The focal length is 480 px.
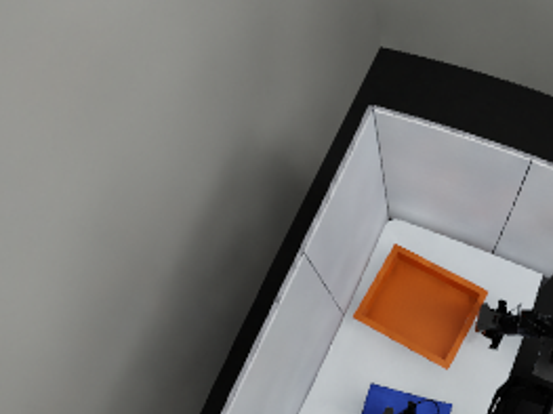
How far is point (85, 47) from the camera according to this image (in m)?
1.078

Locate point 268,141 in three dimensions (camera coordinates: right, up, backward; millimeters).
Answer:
(-37, 285, -2066)

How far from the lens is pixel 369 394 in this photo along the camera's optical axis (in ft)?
4.693

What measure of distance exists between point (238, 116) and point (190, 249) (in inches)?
21.05

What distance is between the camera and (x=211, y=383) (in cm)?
228.6

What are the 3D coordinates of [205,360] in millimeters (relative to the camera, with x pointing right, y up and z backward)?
(-343, -720, -2151)

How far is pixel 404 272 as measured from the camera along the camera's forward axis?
5.168ft

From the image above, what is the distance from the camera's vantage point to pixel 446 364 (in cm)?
133.8

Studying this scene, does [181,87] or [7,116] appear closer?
[7,116]

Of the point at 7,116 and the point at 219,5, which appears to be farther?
the point at 219,5

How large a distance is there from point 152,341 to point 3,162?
3.231 ft

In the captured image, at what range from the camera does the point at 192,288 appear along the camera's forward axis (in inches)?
73.78

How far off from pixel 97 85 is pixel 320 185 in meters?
1.653

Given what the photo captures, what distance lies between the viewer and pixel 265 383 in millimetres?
1079

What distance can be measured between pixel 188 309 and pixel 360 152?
1.077 metres

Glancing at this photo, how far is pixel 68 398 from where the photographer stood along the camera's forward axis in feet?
4.431
